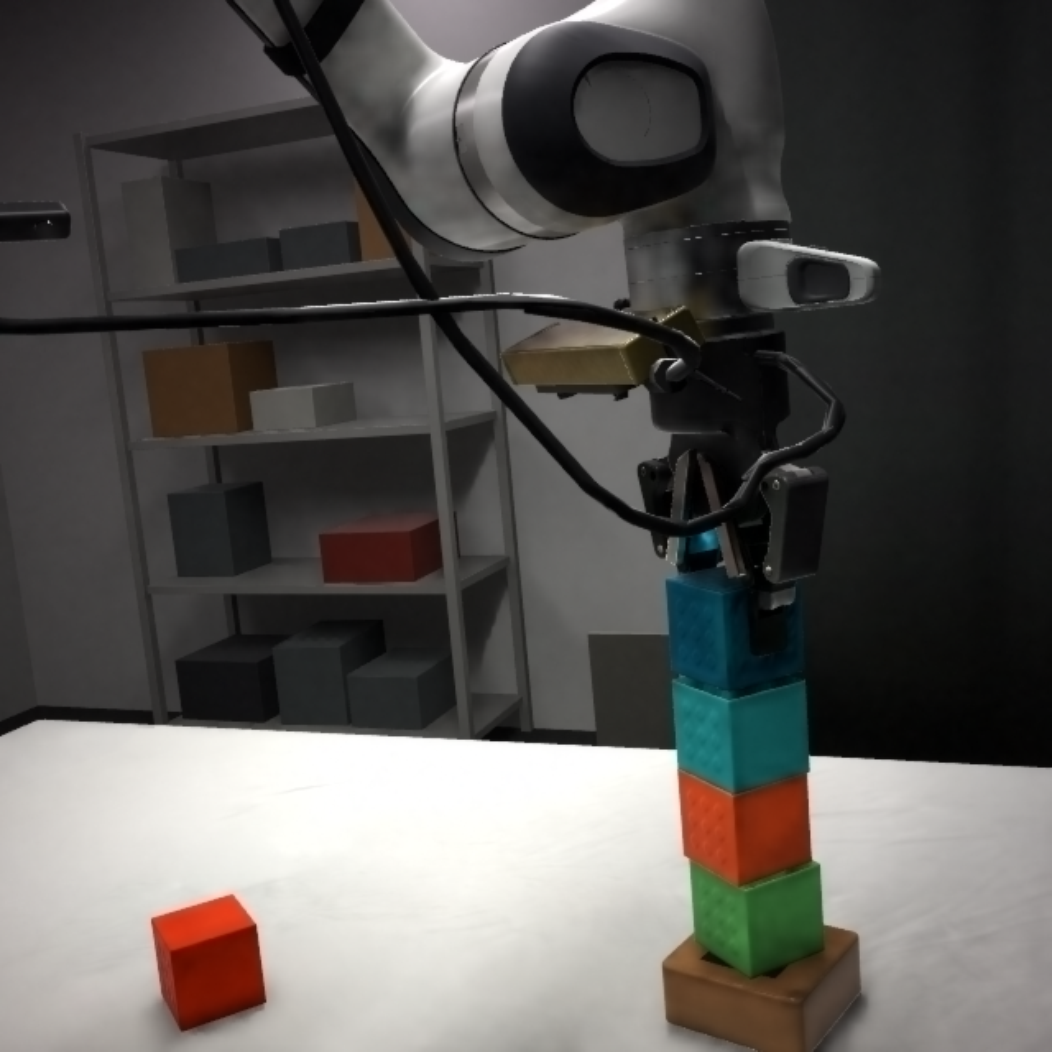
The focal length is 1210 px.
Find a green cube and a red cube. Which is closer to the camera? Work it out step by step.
Green cube: pixel (742, 918), depth ≈ 67.3 cm
Red cube: pixel (198, 944), depth ≈ 74.1 cm
Depths: 67.3 < 74.1
Closer to the camera: green cube
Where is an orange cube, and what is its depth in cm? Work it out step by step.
Pixel: (745, 832)
Opposite edges: (682, 829), (809, 822)
Span in pixels = √((809 - 682)² + (829 - 822)²) = 127 px
Physical span ≈ 7.3 cm
Depth = focal length · physical span / span in pixels = 1210 · 7.3 / 127 = 69.6 cm
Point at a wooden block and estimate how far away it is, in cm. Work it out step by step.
Pixel: (753, 1023)
Opposite edges: (664, 999), (861, 984)
Span in pixels = √((861 - 664)² + (999 - 984)²) = 198 px
Physical span ≈ 11.8 cm
Depth = focal length · physical span / span in pixels = 1210 · 11.8 / 198 = 72.1 cm
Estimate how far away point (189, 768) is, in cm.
122.9
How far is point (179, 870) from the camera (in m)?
0.98
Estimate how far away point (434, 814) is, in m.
1.05
